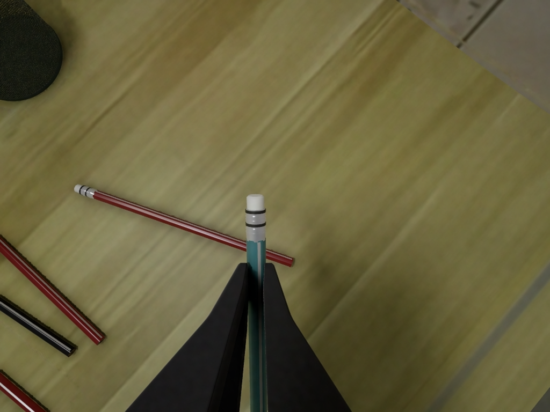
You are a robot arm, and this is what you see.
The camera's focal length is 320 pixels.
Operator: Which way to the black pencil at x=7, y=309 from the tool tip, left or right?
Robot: left
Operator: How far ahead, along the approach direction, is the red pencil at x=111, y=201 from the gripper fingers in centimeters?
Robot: roughly 11.5 cm
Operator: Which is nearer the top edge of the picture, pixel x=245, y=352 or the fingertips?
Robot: the fingertips
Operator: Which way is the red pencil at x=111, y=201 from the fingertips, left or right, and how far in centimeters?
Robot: left by 12.2 cm
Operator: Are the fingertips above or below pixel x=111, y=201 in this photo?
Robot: below
